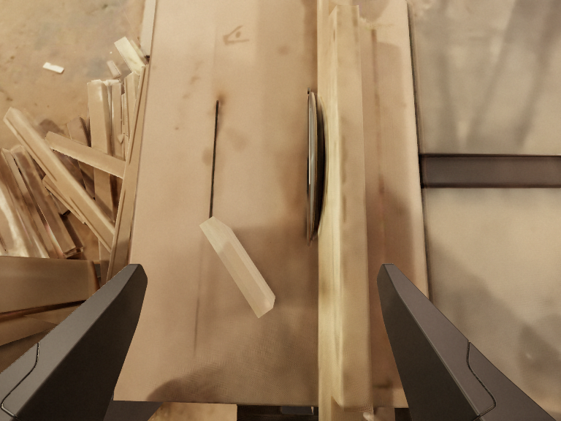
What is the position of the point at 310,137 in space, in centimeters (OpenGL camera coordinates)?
(4.2, 10.1, -40.3)

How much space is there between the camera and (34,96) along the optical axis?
4.479 ft

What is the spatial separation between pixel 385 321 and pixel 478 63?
502mm

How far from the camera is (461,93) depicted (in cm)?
43.2

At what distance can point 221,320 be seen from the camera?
1.184ft

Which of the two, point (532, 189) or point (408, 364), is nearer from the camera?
point (408, 364)

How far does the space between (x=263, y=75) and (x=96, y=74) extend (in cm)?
135.6

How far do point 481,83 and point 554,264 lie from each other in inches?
10.69

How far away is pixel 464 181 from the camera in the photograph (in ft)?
1.348

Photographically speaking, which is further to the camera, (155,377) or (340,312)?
(155,377)

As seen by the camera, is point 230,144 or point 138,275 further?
point 230,144

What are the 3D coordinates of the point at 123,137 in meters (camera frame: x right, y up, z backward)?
(-0.663, 0.306, -1.228)

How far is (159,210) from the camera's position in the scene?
38.7 cm

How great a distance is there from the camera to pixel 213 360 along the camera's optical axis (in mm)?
352

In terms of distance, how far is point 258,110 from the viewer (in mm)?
412

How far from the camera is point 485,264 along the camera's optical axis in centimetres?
38.4

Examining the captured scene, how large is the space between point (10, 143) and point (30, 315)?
38.84 inches
